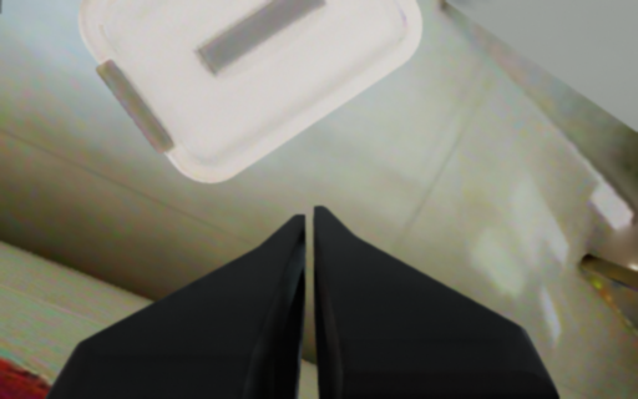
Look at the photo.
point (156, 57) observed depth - 15.4 inches.
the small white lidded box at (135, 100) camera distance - 15.4 inches.
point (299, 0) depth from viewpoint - 15.8 inches.
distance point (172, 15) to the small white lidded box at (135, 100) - 3.2 inches.
